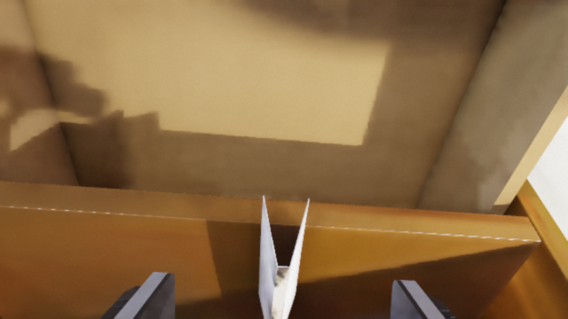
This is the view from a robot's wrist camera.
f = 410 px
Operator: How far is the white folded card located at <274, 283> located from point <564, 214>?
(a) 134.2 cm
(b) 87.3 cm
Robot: b
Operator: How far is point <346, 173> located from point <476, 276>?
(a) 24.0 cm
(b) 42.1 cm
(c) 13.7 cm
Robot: c
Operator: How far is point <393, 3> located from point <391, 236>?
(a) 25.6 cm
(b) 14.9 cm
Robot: b
